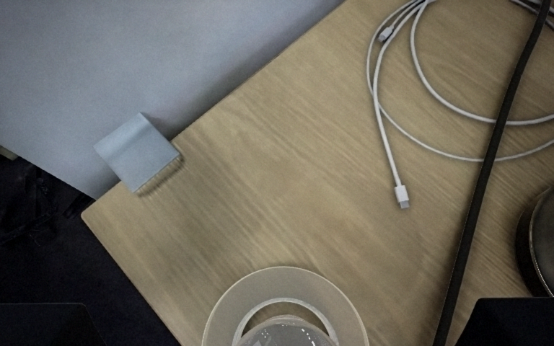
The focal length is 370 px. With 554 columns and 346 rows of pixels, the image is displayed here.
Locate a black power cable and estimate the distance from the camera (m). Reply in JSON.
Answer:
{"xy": [446, 324], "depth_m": 0.292}

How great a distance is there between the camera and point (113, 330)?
1.026 meters

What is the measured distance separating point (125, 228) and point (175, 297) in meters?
0.081

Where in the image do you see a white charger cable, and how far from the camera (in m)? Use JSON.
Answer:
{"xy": [400, 192], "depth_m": 0.346}

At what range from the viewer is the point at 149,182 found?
361mm

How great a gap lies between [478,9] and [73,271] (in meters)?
1.167

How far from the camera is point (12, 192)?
1173mm

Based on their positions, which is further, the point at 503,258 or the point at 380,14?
the point at 380,14

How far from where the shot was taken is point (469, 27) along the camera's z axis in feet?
1.370

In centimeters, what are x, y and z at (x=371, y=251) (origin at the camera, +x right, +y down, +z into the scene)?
(8.6, 7.1, 33.4)

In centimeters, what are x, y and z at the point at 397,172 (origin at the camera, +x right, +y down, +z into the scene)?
(11.8, 0.0, 35.9)

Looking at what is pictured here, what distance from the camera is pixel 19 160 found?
121.1cm

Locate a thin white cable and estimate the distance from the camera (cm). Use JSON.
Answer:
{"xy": [389, 29], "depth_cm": 40.9}

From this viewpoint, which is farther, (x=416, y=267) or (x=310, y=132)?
(x=310, y=132)

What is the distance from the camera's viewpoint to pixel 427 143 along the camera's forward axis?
37.0 cm

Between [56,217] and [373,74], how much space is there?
1111mm

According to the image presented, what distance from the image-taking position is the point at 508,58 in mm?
403

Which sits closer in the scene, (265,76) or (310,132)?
(310,132)

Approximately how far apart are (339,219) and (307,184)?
0.147 feet

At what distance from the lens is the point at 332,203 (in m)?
0.350
